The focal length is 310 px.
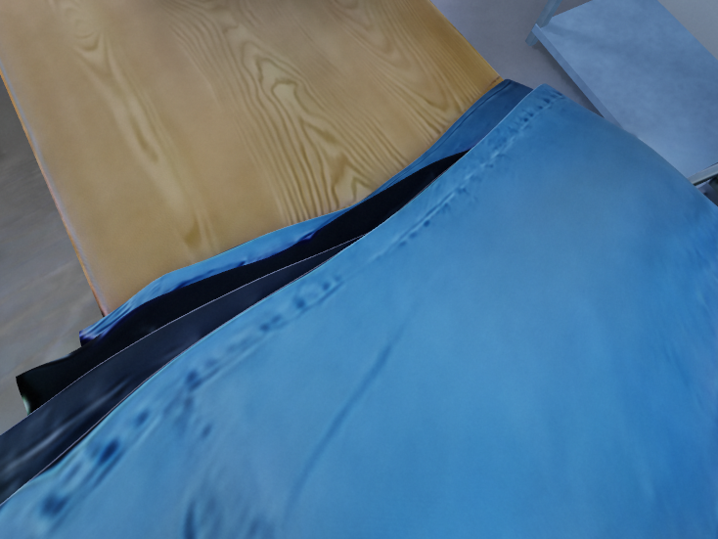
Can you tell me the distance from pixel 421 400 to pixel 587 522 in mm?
107

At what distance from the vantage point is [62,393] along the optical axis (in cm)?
21.0

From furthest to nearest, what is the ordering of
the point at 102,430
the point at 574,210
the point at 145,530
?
the point at 574,210 > the point at 102,430 > the point at 145,530

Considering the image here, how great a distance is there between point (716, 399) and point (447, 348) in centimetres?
16.9

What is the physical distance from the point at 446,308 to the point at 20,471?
296 millimetres

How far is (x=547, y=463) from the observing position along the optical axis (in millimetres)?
189

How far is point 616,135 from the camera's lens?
1.120 feet

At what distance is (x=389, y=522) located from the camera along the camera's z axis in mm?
172

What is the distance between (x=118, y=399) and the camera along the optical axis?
205 millimetres

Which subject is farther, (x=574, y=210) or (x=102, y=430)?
(x=574, y=210)

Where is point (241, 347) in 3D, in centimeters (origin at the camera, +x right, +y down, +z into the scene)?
(-8.2, 5.4, 21.0)

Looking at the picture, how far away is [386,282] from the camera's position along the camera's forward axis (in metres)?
0.25

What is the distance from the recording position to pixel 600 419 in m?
0.20

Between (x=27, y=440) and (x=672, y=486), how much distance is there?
39.5 centimetres

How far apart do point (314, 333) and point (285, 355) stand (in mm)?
26

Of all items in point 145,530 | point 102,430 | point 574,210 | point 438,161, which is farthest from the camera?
point 438,161

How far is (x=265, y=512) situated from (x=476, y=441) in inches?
5.13

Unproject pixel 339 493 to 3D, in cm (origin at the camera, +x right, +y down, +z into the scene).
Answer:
(-1.1, 12.8, 17.5)

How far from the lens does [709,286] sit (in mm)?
242

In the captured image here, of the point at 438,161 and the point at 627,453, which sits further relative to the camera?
the point at 438,161

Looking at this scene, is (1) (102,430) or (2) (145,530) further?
(1) (102,430)

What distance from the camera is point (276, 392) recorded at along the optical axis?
0.649 feet

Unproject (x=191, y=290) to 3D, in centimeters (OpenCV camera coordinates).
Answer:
(-16.3, 2.0, 29.4)
